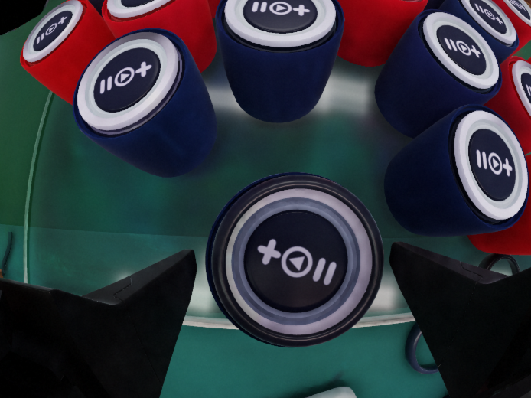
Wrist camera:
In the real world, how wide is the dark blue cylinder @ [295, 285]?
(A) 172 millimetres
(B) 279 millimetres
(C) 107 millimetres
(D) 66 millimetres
D
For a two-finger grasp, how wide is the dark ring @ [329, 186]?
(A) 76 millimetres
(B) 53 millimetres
A
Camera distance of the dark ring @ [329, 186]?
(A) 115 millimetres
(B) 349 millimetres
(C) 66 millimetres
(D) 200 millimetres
A
